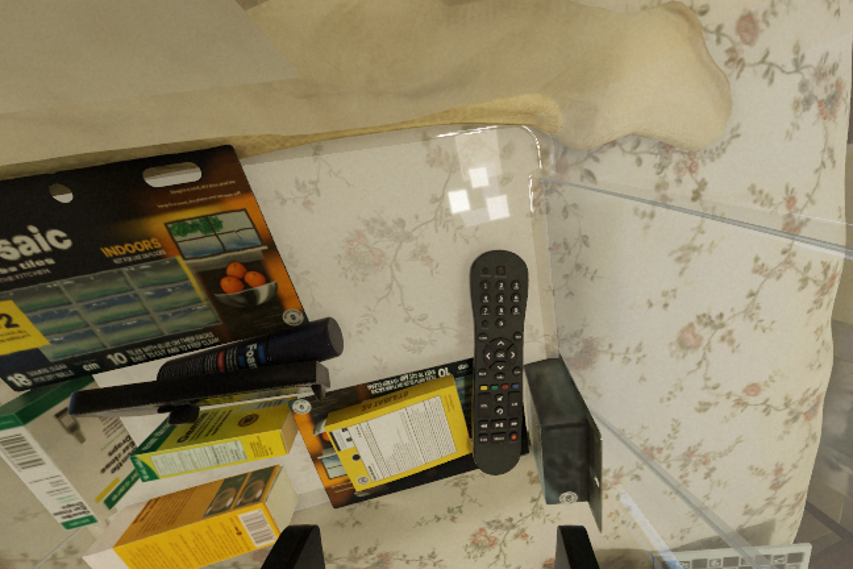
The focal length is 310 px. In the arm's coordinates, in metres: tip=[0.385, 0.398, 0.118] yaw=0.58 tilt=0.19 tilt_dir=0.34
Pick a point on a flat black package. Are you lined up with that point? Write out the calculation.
Flat black package: at (225, 281)
Spot straight below the gripper: (422, 298)
Gap right in the image: about -0.136 m
Gap up in the image: about 0.029 m
Image right, in the arm's axes = (cos(yaw), sin(yaw)) = (cos(0.58), sin(0.58)) = (0.836, 0.548)
Image up, in the arm's axes = (-sin(yaw), cos(yaw)) = (-0.548, 0.836)
Move = gap right * image right + gap up * image up = -0.136 * (0.836, 0.548) + 0.029 * (-0.548, 0.836) = (-0.130, -0.050) m
Target = tip + move = (0.385, 0.398) + (-0.130, -0.050) = (0.255, 0.348) m
Length of the move = sqrt((-0.130)^2 + (-0.050)^2) = 0.139 m
Lined up (within 0.02 m)? 0.139 >= 0.02, so no
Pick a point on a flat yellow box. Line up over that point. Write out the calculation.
Flat yellow box: at (379, 448)
Spot straight below the gripper: (422, 298)
Gap right in the image: about -0.043 m
Gap up in the image: about -0.122 m
Image right, in the arm's axes = (cos(yaw), sin(yaw)) = (cos(0.58), sin(0.58)) = (0.836, 0.548)
Image up, in the arm's axes = (-sin(yaw), cos(yaw)) = (-0.548, 0.836)
Move = gap right * image right + gap up * image up = -0.043 * (0.836, 0.548) + (-0.122) * (-0.548, 0.836) = (0.031, -0.126) m
Target = tip + move = (0.385, 0.398) + (0.031, -0.126) = (0.416, 0.272) m
Length of the move = sqrt(0.031^2 + (-0.126)^2) = 0.130 m
Lined up already (within 0.02 m)? 0.130 >= 0.02, so no
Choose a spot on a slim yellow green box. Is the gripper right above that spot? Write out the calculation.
Slim yellow green box: at (233, 431)
Spot straight below the gripper: (422, 298)
Gap right in the image: about -0.150 m
Gap up in the image: about -0.088 m
Image right, in the arm's axes = (cos(yaw), sin(yaw)) = (cos(0.58), sin(0.58)) = (0.836, 0.548)
Image up, in the arm's axes = (-sin(yaw), cos(yaw)) = (-0.548, 0.836)
Move = gap right * image right + gap up * image up = -0.150 * (0.836, 0.548) + (-0.088) * (-0.548, 0.836) = (-0.077, -0.156) m
Target = tip + move = (0.385, 0.398) + (-0.077, -0.156) = (0.308, 0.242) m
Length of the move = sqrt((-0.077)^2 + (-0.156)^2) = 0.174 m
Lined up (within 0.02 m)? 0.174 >= 0.02, so no
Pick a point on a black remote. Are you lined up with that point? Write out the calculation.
Black remote: at (494, 402)
Spot straight below the gripper: (422, 298)
Gap right in the image: about 0.056 m
Gap up in the image: about -0.083 m
Image right, in the arm's axes = (cos(yaw), sin(yaw)) = (cos(0.58), sin(0.58)) = (0.836, 0.548)
Image up, in the arm's axes = (-sin(yaw), cos(yaw)) = (-0.548, 0.836)
Move = gap right * image right + gap up * image up = 0.056 * (0.836, 0.548) + (-0.083) * (-0.548, 0.836) = (0.092, -0.039) m
Target = tip + move = (0.385, 0.398) + (0.092, -0.039) = (0.477, 0.359) m
Length of the move = sqrt(0.092^2 + (-0.039)^2) = 0.100 m
Lined up (within 0.02 m)? 0.100 >= 0.02, so no
